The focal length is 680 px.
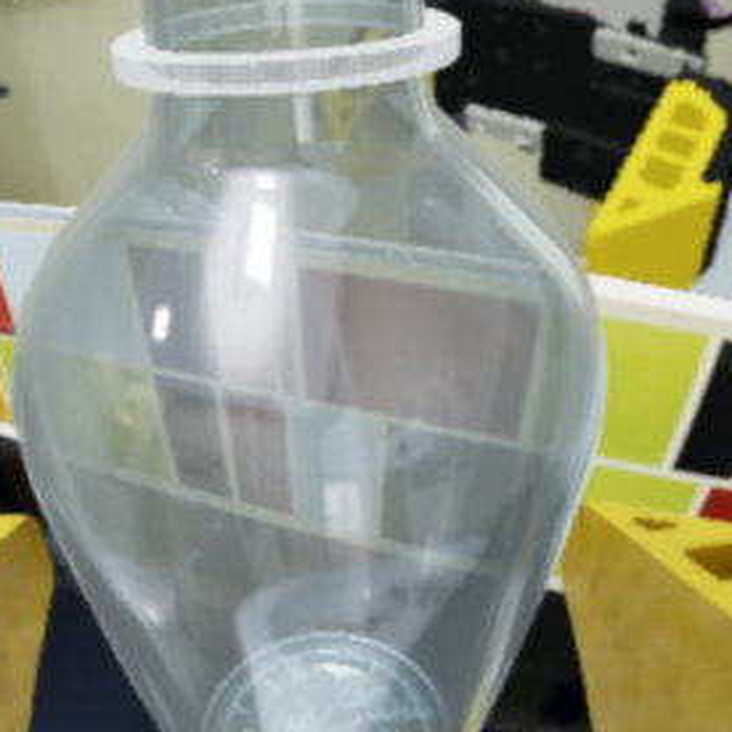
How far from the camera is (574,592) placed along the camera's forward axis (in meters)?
0.098

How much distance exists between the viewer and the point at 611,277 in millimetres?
122

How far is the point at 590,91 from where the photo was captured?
102mm

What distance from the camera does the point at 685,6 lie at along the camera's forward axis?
0.089 m

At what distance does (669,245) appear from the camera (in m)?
0.114

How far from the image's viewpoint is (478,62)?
0.105 m

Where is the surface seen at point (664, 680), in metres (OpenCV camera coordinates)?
(0.036, 0.037, 0.071)

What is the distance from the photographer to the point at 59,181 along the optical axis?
143mm

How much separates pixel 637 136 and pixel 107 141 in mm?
106

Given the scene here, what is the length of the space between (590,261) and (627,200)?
1.4 cm

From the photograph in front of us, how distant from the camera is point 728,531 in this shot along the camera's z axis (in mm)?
81

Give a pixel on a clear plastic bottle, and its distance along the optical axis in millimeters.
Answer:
(200, 436), 46 millimeters

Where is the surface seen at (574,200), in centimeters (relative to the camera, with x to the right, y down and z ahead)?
(3.7, -2.9, 11.5)
